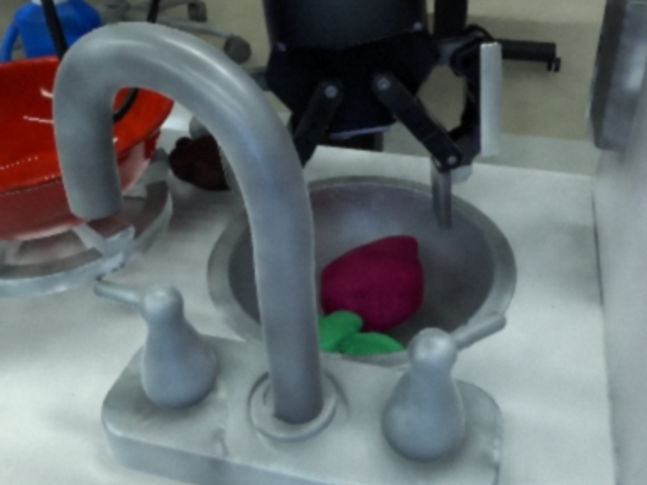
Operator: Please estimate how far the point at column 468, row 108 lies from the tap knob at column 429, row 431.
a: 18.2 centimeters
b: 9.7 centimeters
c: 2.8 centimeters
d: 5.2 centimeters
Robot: a
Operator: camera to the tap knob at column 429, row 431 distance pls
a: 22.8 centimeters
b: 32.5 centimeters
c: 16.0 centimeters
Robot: a
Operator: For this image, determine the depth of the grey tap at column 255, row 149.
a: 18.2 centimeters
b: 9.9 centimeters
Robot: a
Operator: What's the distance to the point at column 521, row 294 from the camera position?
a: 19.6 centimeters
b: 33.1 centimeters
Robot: b
